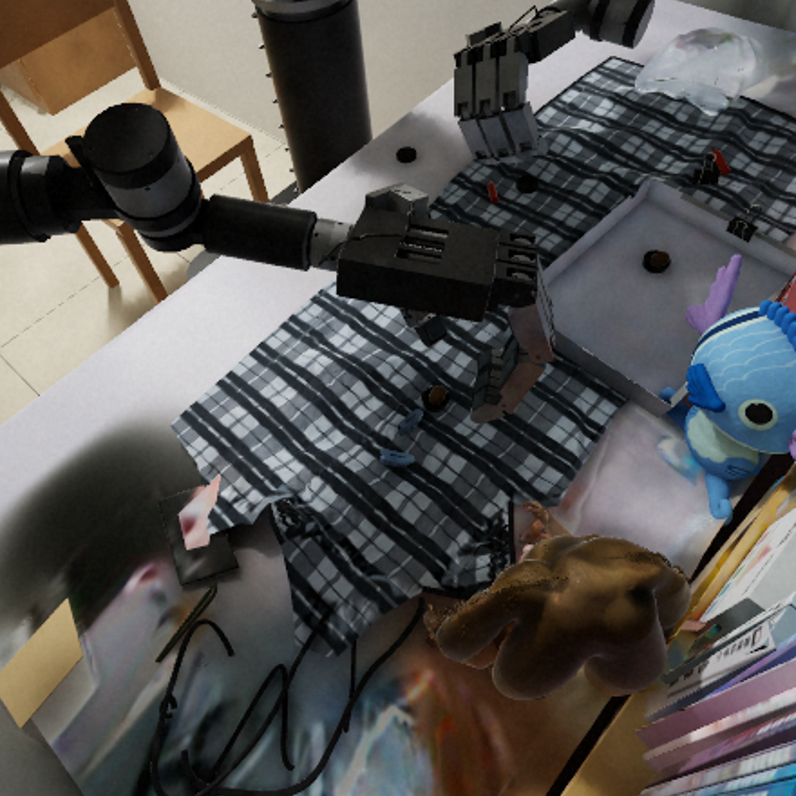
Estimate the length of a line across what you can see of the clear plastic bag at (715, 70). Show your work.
Actual size: about 15.5 cm
Opposite edges: (660, 52), (755, 84)
Apparent size = sqrt((755 - 660)^2 + (84 - 52)^2) = 100 px
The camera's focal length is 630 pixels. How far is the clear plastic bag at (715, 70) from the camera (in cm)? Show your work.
Distance from the camera = focal length * actual size / apparent size = 630 * 15.5 / 100 = 97.7 cm
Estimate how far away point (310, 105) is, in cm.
101.5
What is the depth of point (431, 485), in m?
0.678
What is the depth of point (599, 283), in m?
0.808
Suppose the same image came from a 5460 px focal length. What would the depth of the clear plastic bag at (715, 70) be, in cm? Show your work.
Distance from the camera = focal length * actual size / apparent size = 5460 * 15.5 / 100 = 846.3 cm
